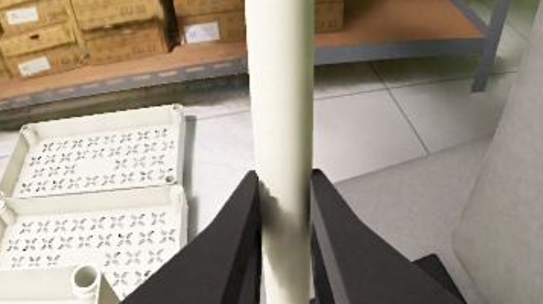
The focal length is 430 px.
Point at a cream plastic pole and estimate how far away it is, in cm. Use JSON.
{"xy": [288, 285], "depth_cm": 12.8}
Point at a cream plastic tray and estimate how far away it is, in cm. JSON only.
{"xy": [101, 125], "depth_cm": 78.9}
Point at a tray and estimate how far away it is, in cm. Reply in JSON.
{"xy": [38, 209], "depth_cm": 64.3}
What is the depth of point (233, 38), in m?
0.806
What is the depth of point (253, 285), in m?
0.102
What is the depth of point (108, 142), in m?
0.781
